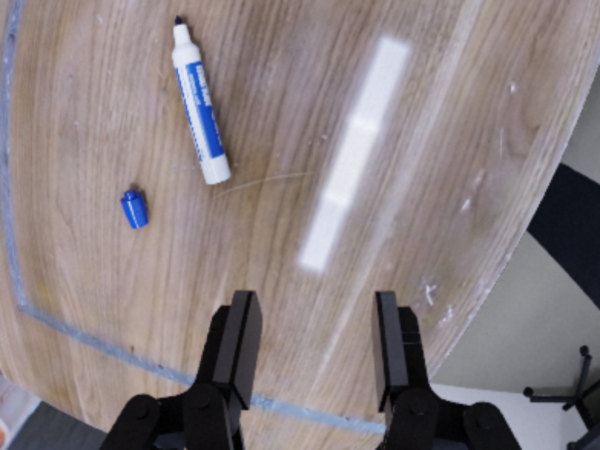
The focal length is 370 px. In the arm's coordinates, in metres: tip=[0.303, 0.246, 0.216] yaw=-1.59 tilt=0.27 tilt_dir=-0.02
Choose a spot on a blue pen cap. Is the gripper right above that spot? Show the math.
Blue pen cap: pixel (135, 221)
Where the gripper would land: (325, 186)
Gap right in the image ≈ -0.145 m
Gap up in the image ≈ -0.020 m
Image right, in the arm's axes = (cos(yaw), sin(yaw)) = (cos(-1.59), sin(-1.59)) = (-0.019, -1.000)
Image up, in the arm's axes = (-sin(yaw), cos(yaw)) = (1.000, -0.019)
Move = gap right · image right + gap up · image up = -0.145 · (-0.019, -1.000) + (-0.020) · (1.000, -0.019) = (-0.017, 0.145) m
New position = tip + move = (0.303, 0.246) + (-0.017, 0.145) = (0.286, 0.391) m
Length of the move = √((-0.017)² + 0.145²) = 0.146 m
Lined up (within 0.02 m)? 0.146 ≥ 0.02, so no
